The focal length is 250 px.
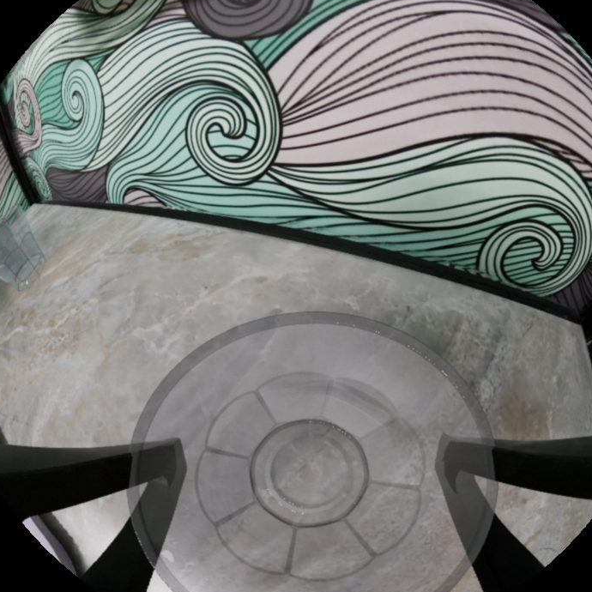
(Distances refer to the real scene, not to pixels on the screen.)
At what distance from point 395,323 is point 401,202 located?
0.370 feet

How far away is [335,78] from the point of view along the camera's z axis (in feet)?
0.46

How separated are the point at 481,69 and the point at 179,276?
288mm

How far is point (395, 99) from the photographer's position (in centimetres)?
13.8

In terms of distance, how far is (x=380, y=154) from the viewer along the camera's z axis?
178 millimetres

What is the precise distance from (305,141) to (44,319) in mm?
313

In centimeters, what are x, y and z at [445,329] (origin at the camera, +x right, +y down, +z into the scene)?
(10.7, 2.5, 15.8)

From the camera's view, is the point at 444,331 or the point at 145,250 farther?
the point at 145,250

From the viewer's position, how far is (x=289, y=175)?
223mm

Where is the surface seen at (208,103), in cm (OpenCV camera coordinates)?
(-8.7, -18.5, 18.5)

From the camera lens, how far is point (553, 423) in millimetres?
99

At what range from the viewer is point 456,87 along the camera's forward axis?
0.11 metres

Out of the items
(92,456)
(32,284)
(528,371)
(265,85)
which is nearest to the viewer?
(92,456)

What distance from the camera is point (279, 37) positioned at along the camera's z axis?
4.84 inches

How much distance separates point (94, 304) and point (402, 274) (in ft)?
0.89

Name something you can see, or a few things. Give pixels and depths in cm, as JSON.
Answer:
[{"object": "clear container", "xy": [378, 517], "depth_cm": 6.4}, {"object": "tall clear glass", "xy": [24, 252], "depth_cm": 17.8}]

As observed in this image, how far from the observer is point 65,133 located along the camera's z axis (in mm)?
248

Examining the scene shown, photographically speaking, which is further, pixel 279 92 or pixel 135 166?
pixel 135 166
